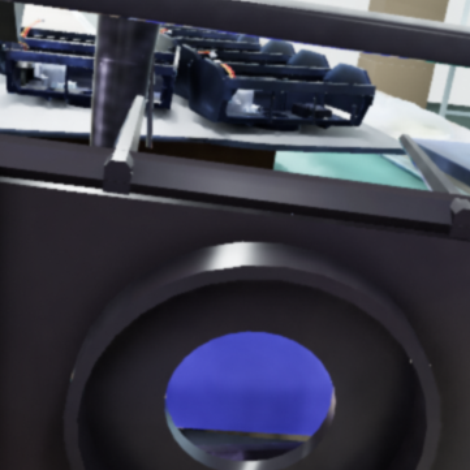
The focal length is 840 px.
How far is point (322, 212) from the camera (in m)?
0.128
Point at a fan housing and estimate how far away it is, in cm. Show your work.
Pixel: (307, 95)
Edges: (187, 93), (373, 98)
Size in the image = √((373 − 187)² + (98 − 93)²) = 186 px
Actual size ≈ 20.6 cm
Depth = focal length × actual size / size in the image = 840 × 20.6 / 186 = 93.0 cm
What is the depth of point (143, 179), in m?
0.126
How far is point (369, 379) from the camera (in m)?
0.140
